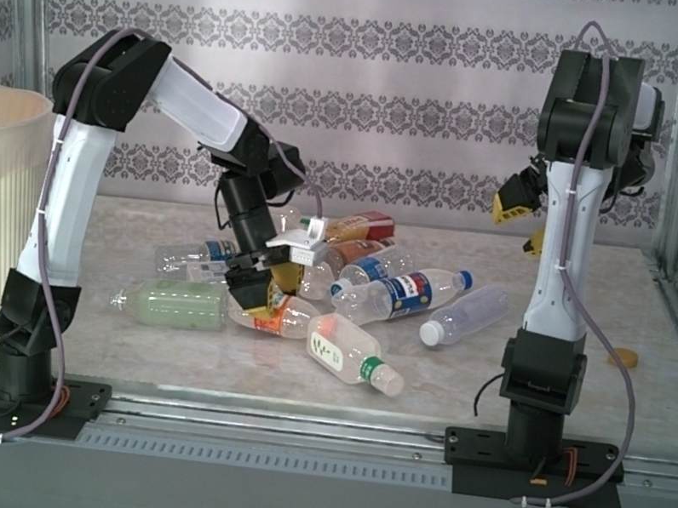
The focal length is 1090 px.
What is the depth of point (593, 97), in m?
1.229
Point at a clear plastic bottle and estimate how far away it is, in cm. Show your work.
Pixel: (493, 302)
Opposite edges: (461, 297), (478, 330)
Apparent span = √((478 - 461)² + (330 - 297)²) = 37 px
Actual span ≈ 5.3 cm
Depth = focal length · actual span / apparent span = 1090 · 5.3 / 37 = 156.1 cm
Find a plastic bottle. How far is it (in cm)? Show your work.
Pixel: (152, 300)
Opposite edges: (118, 299), (227, 307)
Apparent span = √((227 - 118)² + (307 - 299)²) = 109 px
Actual span ≈ 15.4 cm
Depth = focal length · actual span / apparent span = 1090 · 15.4 / 109 = 154.0 cm
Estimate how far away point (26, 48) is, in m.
2.003
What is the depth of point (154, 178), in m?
2.070
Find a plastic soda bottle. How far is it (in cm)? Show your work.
Pixel: (372, 307)
Opposite edges: (395, 275), (404, 314)
Apparent span = √((404 - 395)² + (314 - 275)²) = 40 px
Actual span ≈ 5.9 cm
Depth = focal length · actual span / apparent span = 1090 · 5.9 / 40 = 160.8 cm
